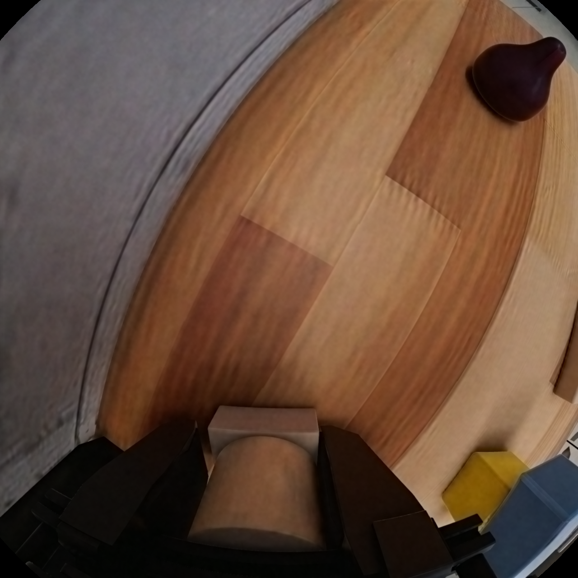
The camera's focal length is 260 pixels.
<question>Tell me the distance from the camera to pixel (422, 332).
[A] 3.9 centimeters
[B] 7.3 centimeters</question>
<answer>B</answer>
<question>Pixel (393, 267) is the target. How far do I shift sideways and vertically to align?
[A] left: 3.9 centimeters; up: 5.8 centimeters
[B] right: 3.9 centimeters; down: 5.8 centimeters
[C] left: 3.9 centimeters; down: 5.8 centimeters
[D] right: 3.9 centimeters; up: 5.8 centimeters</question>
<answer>D</answer>
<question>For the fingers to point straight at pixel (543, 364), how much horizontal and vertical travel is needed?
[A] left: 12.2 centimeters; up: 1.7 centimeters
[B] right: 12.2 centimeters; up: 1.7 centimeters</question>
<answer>B</answer>
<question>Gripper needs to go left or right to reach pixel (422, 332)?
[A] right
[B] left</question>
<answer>A</answer>
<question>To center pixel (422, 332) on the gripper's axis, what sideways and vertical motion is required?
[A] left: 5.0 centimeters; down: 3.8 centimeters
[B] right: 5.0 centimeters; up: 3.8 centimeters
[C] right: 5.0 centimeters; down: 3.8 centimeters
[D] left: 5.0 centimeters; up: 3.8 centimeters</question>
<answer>B</answer>
